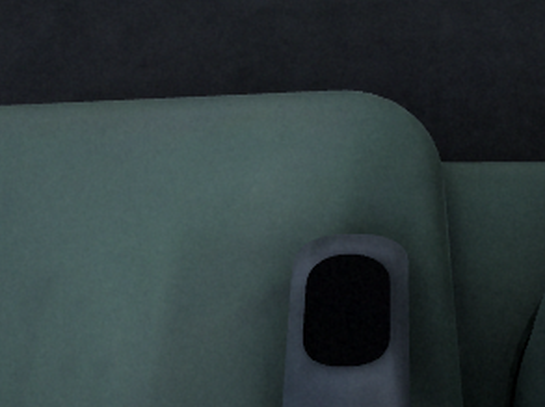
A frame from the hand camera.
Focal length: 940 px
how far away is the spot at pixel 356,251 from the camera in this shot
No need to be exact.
18 cm
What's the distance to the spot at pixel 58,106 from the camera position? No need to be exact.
25 cm
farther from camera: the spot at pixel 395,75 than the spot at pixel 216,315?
yep
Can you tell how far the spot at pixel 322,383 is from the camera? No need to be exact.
16 cm
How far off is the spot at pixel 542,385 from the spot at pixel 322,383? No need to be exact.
6 cm
